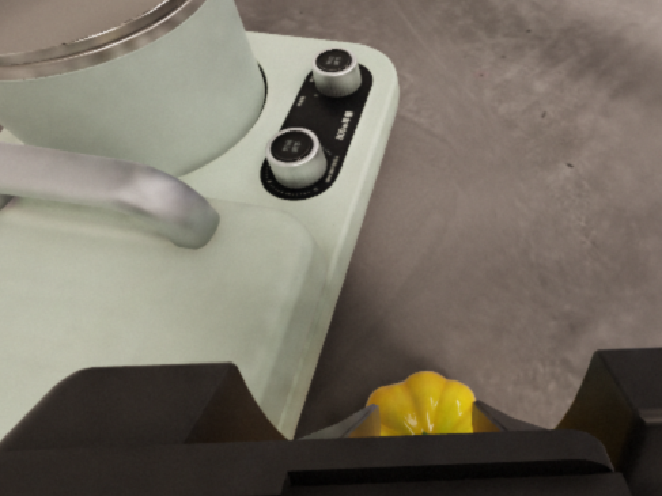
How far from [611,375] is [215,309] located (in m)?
0.182

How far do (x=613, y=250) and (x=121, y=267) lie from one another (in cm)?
29.9

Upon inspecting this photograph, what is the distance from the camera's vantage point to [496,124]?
34.1 cm

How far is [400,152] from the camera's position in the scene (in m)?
0.347

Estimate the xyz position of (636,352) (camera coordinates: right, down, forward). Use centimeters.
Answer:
(3.6, 1.2, 4.1)

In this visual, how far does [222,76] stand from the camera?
27.8cm

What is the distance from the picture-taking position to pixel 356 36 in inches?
17.27

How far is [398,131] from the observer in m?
0.360

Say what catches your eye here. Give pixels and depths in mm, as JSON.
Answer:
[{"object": "small green pot", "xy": [89, 105], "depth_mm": 251}]

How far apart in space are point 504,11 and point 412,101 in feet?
0.570

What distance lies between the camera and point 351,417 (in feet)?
0.411

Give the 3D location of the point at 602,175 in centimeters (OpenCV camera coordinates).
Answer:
(22.5, -5.9, 29.1)

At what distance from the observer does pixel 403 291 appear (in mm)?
284

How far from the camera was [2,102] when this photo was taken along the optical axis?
10.05 inches

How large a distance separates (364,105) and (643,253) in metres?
0.229
